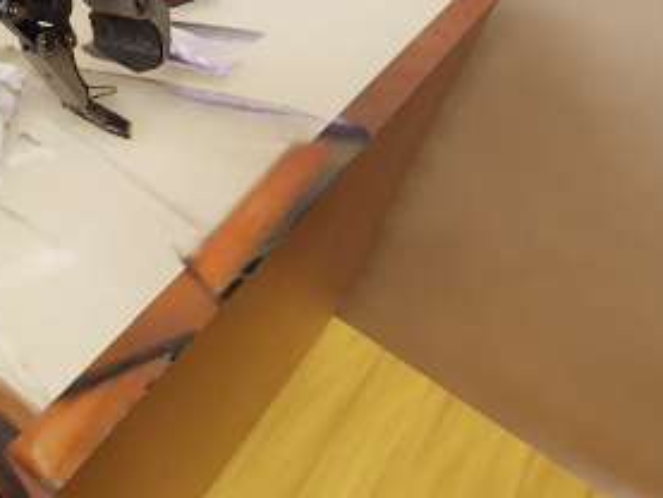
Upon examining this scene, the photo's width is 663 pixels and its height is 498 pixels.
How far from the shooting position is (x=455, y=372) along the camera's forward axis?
1.135m

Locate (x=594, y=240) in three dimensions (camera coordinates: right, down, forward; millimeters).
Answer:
(335, -11, 810)

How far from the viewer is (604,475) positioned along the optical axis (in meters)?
1.109

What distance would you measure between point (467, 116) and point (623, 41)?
7.52 inches

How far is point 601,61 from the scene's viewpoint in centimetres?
66.4

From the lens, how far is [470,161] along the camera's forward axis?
824 mm

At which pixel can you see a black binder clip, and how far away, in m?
[125, 130], 0.380 m

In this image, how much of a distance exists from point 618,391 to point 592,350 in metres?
0.086

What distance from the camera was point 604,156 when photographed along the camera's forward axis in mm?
731

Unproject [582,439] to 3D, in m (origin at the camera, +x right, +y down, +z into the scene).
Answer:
(0.425, 0.327, 1.076)

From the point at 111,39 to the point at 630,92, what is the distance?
0.546 meters

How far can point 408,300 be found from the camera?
1.073 meters

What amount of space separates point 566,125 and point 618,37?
0.114 m

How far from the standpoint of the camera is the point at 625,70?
65.9cm

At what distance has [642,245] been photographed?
78.1 centimetres
